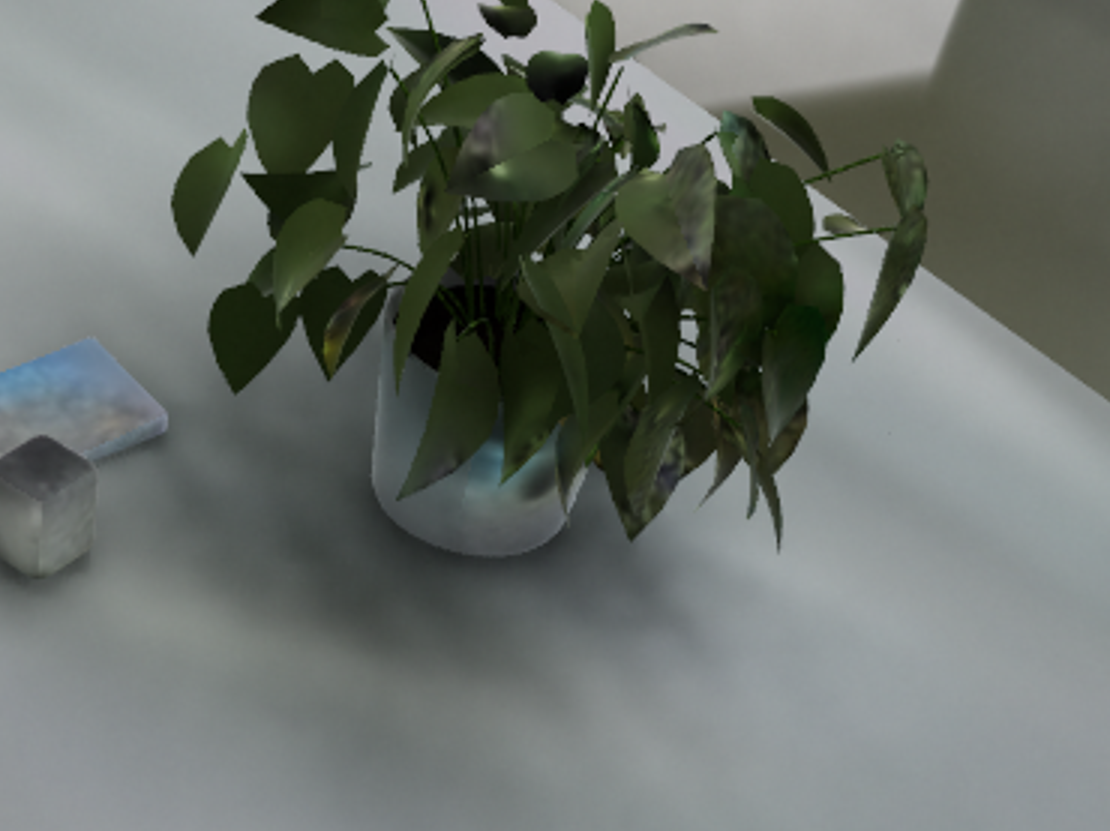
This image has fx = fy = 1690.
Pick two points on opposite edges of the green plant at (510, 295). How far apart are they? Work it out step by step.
True span ≈ 30.7 cm
Edges: (398, 524), (636, 42)
Span in pixels = √((636 − 398)² + (524 − 42)²) = 538 px
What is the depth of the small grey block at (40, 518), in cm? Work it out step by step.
True span ≈ 7.9 cm
Edges: (40, 435), (40, 579)
Span in pixels = 579 − 435 = 144 px
Depth = focal length × true span / span in pixels = 1690 × 7.9 / 144 = 92.7 cm
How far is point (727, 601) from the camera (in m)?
1.017
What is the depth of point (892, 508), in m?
1.113
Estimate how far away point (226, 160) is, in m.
0.988
